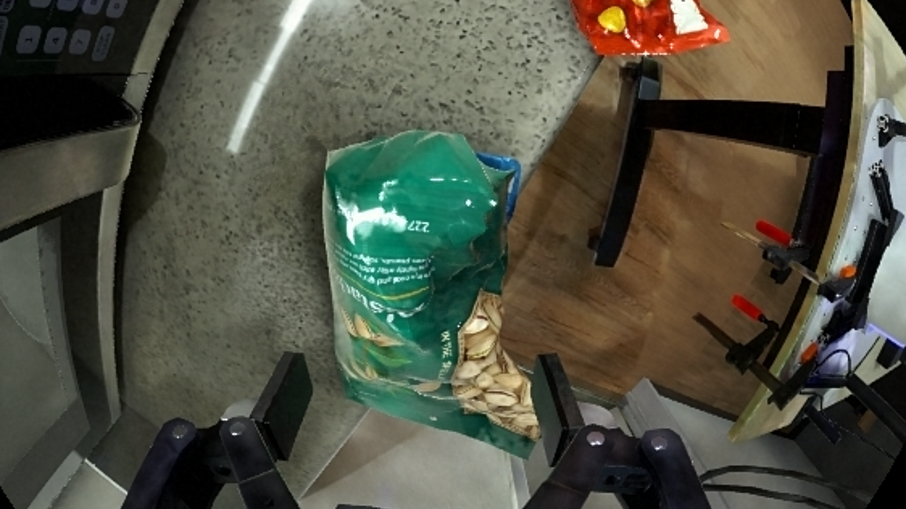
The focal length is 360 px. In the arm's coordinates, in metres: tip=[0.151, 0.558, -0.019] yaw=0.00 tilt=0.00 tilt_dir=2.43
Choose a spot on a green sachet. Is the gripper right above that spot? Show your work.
Green sachet: pixel (397, 347)
Where the gripper would land: (422, 345)
Error right in the image ~ -0.013 m
Error up in the image ~ -0.014 m
Image right, in the arm's axes = (cos(yaw), sin(yaw)) = (cos(0.00), sin(0.00)) = (1.000, 0.000)
Image up, in the arm's axes = (-sin(yaw), cos(yaw)) = (0.000, 1.000)
Move = error right * image right + error up * image up = -0.013 * (1.000, 0.000) + (-0.014) * (0.000, 1.000) = (-0.013, -0.014) m
Target = tip + move = (0.151, 0.558) + (-0.013, -0.014) = (0.138, 0.544) m
Distance to move = sqrt((-0.013)**2 + (-0.014)**2) = 0.019 m
Lined up (within 0.02 m)? 0.019 < 0.02, so yes
